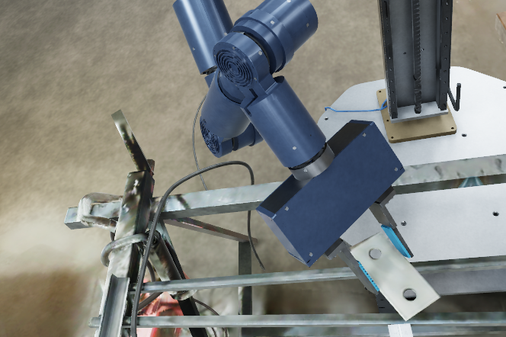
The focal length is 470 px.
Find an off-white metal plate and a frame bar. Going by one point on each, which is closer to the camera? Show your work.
Off-white metal plate: at (395, 282), depth ≈ 54.9 cm
Frame bar: at (138, 185), depth ≈ 84.9 cm
Comparison: 54.9 < 84.9
Answer: off-white metal plate
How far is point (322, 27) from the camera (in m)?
2.274
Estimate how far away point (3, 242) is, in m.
2.056
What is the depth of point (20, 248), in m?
2.000
